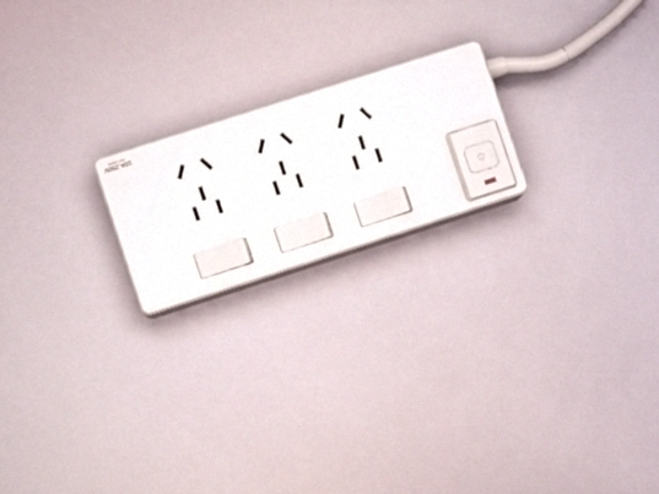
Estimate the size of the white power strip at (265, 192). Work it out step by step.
True size ≈ 21.6 cm
Opposite edges: (117, 241), (504, 115)
Apparent size = √((504 − 117)² + (241 − 115)²) = 407 px
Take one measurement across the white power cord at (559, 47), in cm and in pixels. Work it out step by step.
True size ≈ 7.9 cm
Opposite edges: (508, 73), (631, 13)
Apparent size = √((631 − 508)² + (73 − 13)²) = 137 px
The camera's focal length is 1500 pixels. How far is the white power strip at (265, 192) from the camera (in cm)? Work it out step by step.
Depth = focal length × true size ÷ apparent size = 1500 × 21.6 ÷ 407 = 79.6 cm
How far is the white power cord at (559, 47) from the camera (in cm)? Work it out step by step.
Depth = focal length × true size ÷ apparent size = 1500 × 7.9 ÷ 137 = 86.5 cm
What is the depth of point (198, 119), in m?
0.815
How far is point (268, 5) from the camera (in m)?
0.821
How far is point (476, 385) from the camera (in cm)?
82.1
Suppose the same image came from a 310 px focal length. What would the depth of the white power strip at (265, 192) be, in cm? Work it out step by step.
Depth = focal length × true size ÷ apparent size = 310 × 21.6 ÷ 407 = 16.5 cm
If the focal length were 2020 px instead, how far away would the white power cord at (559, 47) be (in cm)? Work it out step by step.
Depth = focal length × true size ÷ apparent size = 2020 × 7.9 ÷ 137 = 116.5 cm
